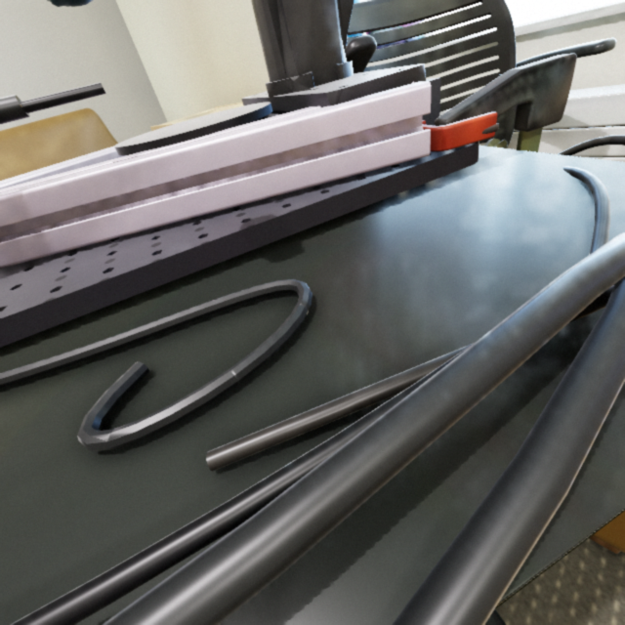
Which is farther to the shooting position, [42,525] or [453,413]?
[42,525]

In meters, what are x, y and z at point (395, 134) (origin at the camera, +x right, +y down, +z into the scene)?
(0.051, -0.109, 0.195)

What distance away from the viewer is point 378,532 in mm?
68

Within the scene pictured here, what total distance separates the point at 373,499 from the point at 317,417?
0.91 inches

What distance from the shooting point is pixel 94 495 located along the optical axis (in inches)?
3.46

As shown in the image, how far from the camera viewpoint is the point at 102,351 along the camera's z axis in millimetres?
135

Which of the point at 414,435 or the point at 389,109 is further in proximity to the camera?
the point at 389,109

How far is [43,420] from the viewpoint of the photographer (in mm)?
115

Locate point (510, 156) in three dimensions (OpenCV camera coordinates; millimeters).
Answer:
(142, -112, 229)

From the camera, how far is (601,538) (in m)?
0.540

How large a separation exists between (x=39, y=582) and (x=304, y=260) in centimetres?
14.5

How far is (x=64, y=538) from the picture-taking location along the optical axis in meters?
0.080

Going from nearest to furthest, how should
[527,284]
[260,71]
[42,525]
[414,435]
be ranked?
[414,435] → [42,525] → [527,284] → [260,71]

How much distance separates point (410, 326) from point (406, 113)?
0.135 metres

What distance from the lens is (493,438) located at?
0.257ft

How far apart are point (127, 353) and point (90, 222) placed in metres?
0.103

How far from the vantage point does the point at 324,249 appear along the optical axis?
176 mm
